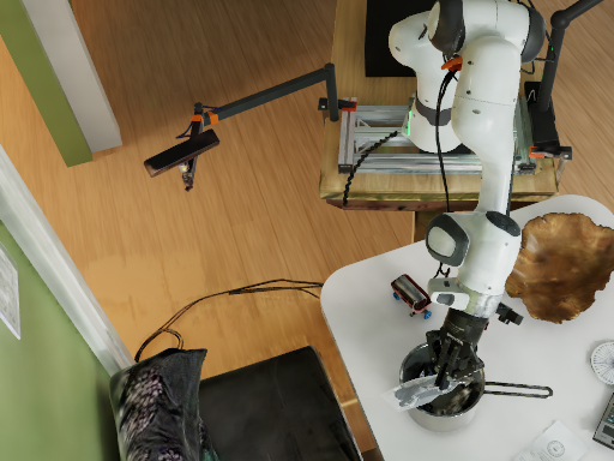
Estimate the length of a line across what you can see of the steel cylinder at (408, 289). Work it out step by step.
Physical size ≈ 8.5 cm
Opposite edges: (397, 278), (423, 304)
Apparent size = √((423 - 397)² + (304 - 278)²) = 37 px
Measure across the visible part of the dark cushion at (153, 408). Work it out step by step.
Physical size ≈ 19.3 cm
Opposite edges: (114, 413), (197, 404)
Apparent size = √((197 - 114)² + (413 - 404)²) = 83 px
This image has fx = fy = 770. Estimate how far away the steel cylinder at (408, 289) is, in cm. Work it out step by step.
Distance = focal length · physical size / apparent size = 770 · 8.5 / 37 = 176.9 cm
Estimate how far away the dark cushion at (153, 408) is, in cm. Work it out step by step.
Distance = focal length · physical size / apparent size = 770 · 19.3 / 83 = 179.0 cm
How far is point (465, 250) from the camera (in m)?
1.378
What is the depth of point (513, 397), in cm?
163.1
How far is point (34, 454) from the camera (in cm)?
128.0
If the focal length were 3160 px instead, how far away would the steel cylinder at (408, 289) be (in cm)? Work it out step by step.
Distance = focal length · physical size / apparent size = 3160 · 8.5 / 37 = 725.9 cm
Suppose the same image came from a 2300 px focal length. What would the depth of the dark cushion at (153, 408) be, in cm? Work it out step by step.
Distance = focal length · physical size / apparent size = 2300 · 19.3 / 83 = 534.8 cm
